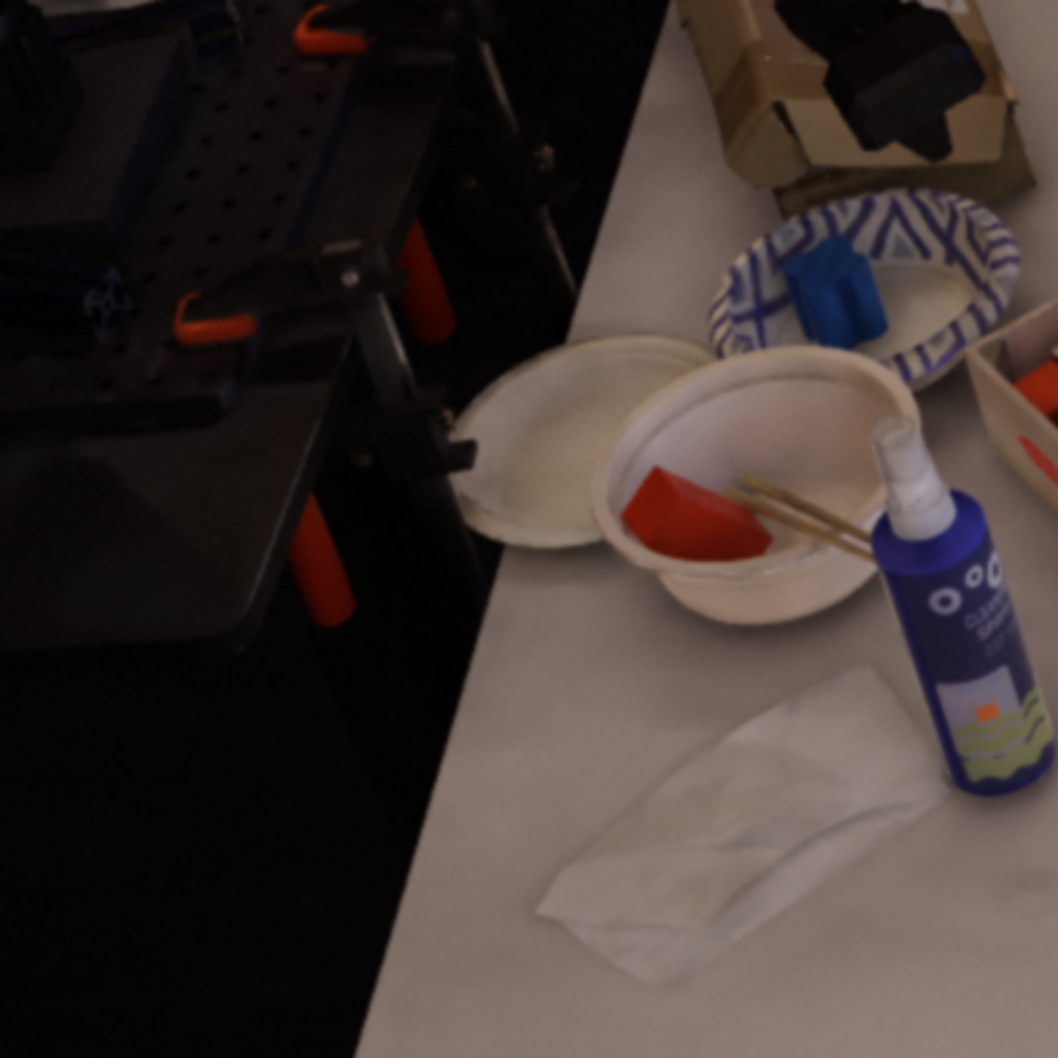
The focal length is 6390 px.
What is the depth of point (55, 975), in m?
4.009
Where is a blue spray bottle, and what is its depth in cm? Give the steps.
Pixel: (970, 622)
Edges: (908, 658), (1019, 621)
Size in pixels = √((1019 − 908)² + (658 − 621)²) = 117 px
Real size ≈ 5.0 cm
Depth = focal length × real size ÷ size in pixels = 6390 × 5.0 ÷ 117 = 273.1 cm
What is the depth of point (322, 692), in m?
4.158
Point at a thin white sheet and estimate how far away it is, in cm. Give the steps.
Pixel: (848, 789)
Edges: (583, 941), (909, 715)
Size in pixels = √((909 − 583)² + (941 − 715)²) = 397 px
Real size ≈ 17.9 cm
Depth = focal length × real size ÷ size in pixels = 6390 × 17.9 ÷ 397 = 288.1 cm
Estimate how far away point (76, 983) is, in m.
3.998
